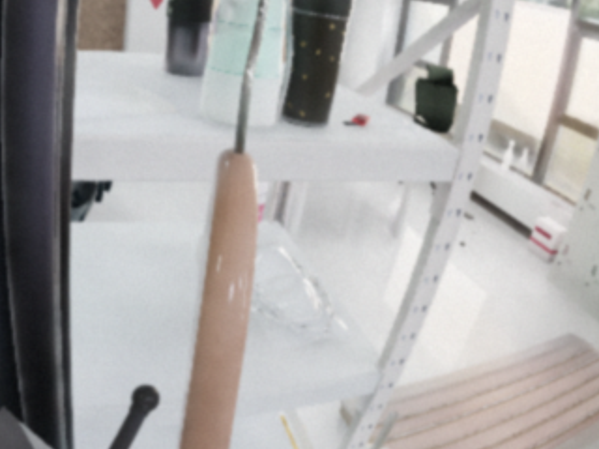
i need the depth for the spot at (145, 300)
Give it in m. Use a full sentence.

From the viewpoint of this photo, the spot at (145, 300) is 0.949 metres away.

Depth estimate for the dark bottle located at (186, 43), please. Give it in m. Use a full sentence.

The z-distance from the camera to the dark bottle located at (186, 43) is 0.811 metres.

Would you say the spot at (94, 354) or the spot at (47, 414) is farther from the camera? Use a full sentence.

Of the pair the spot at (94, 354) and the spot at (47, 414), the one farther out is the spot at (94, 354).

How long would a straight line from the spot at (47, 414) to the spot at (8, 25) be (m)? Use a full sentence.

The actual distance between the spot at (47, 414) and the spot at (8, 25) is close to 0.120 metres.

